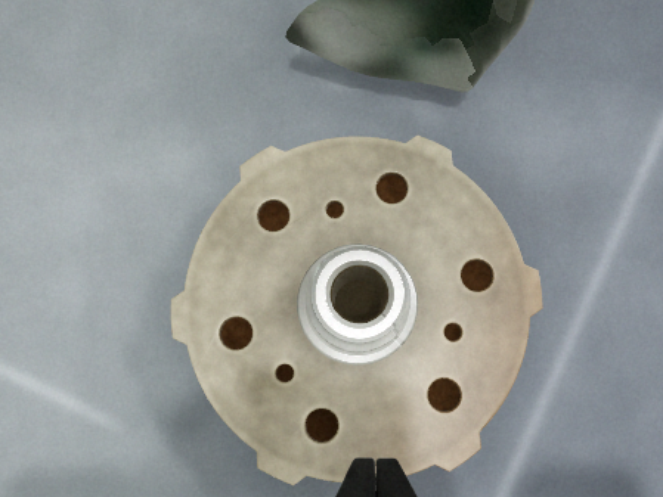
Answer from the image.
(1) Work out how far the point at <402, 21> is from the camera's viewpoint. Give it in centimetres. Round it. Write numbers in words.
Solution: twenty centimetres
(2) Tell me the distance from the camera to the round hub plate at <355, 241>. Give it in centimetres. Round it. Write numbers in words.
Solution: twenty centimetres
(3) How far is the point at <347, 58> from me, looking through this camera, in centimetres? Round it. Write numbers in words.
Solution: twenty-one centimetres
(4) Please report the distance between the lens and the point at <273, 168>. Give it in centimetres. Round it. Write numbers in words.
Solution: twenty centimetres
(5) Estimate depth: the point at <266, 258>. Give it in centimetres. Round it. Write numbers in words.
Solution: twenty centimetres
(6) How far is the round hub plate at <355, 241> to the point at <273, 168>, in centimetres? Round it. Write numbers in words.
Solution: three centimetres
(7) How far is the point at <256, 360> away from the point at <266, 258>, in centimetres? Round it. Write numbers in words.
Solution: three centimetres
